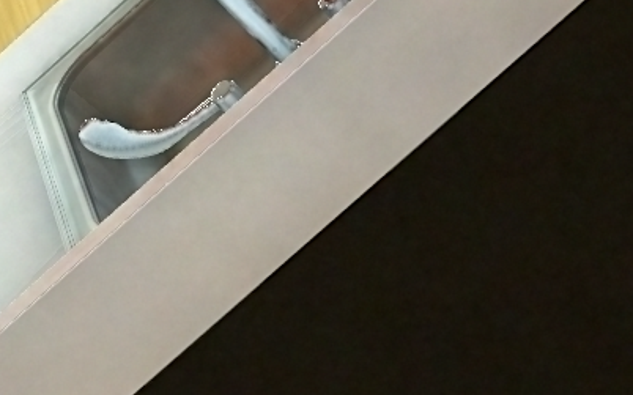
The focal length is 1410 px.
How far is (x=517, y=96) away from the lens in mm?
950

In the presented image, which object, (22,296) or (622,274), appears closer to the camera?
(22,296)

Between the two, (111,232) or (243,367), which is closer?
(111,232)

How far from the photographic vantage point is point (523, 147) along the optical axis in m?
0.972

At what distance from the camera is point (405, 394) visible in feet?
3.440

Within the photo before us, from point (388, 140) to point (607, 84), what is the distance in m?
0.161

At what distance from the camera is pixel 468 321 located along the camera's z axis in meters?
1.033

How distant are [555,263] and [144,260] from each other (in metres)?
0.307

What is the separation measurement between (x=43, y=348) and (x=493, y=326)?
0.329 meters

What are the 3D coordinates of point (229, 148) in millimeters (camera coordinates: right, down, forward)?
(-56, -31, 902)

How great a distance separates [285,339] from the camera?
98.9 centimetres

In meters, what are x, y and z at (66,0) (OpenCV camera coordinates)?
(-0.258, -0.203, 1.462)

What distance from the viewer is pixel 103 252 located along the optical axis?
35.83 inches

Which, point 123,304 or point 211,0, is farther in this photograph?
point 211,0

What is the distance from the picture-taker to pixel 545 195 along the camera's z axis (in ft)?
3.277

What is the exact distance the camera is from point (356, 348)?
1.013 metres
